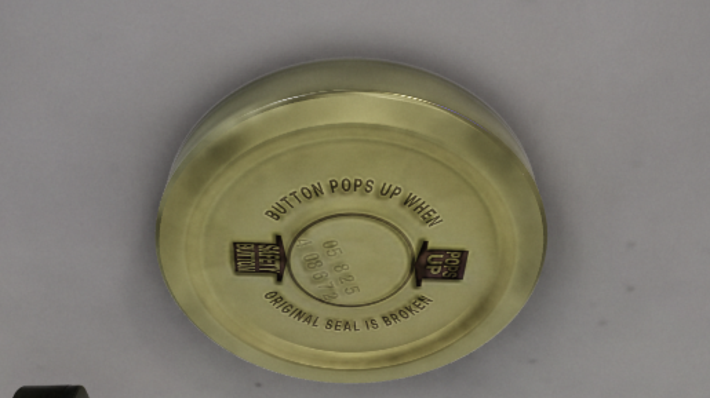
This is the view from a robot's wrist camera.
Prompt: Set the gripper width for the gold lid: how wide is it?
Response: 0.062 m or so.

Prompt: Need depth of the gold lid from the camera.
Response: 0.112 m.

